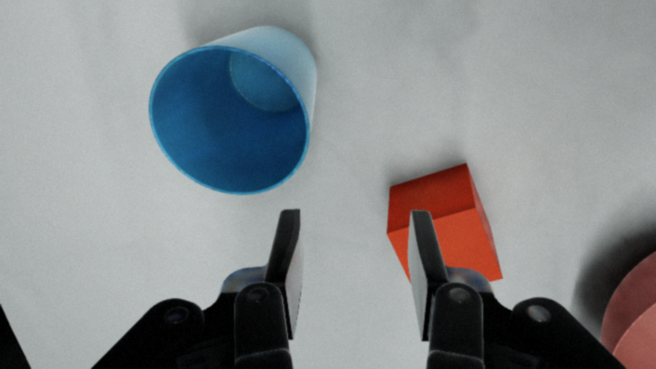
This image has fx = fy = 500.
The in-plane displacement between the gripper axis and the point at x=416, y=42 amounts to 3.5cm to the right and 2.3cm up.
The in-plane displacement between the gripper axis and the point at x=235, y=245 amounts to 9.1cm to the left and 13.5cm down.
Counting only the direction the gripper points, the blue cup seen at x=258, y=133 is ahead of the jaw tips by 13.0cm.
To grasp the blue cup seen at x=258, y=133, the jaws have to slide left.
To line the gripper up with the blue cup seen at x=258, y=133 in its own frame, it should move 5.9cm to the left and 2.6cm down.
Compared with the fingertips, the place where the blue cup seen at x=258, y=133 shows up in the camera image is higher.
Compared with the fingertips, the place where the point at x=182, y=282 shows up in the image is lower.
